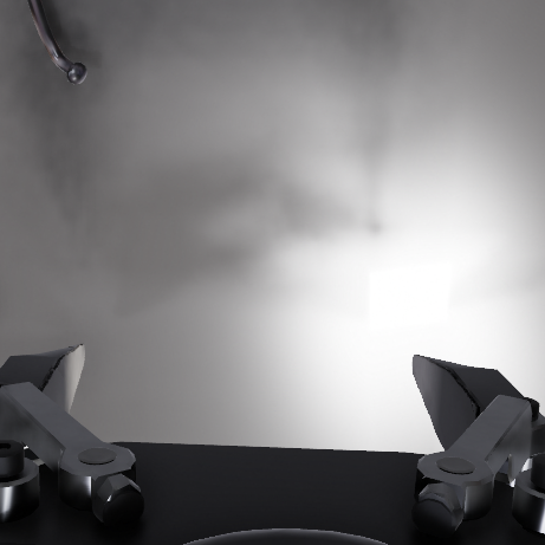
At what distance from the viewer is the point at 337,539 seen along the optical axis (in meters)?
0.092

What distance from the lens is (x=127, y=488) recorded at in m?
0.115

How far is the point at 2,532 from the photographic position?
11.1cm

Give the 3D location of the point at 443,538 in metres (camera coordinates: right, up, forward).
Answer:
(0.023, -0.036, 0.118)

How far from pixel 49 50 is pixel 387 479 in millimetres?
110

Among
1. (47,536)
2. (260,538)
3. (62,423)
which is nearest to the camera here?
(260,538)

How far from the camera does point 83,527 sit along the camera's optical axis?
0.373 feet

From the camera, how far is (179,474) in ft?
0.431

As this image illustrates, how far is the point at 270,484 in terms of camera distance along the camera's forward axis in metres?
0.130

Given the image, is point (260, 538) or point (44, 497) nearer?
point (260, 538)

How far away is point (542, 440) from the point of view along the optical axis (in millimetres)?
162

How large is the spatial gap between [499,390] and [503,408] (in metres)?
0.035

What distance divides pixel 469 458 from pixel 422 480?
1.1cm

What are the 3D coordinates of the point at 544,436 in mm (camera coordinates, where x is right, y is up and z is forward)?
(51, -31, 162)

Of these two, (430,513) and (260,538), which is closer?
(260,538)

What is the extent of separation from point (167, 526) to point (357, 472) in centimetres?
3.5

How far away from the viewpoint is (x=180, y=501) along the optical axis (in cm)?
12.3

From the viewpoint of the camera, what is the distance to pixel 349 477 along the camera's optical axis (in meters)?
0.135

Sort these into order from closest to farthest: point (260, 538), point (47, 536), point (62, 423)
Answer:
point (260, 538), point (47, 536), point (62, 423)

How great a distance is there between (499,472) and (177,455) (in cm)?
5.5

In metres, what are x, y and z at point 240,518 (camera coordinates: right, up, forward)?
(-0.004, -0.034, 0.119)

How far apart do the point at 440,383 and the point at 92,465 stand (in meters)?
0.107
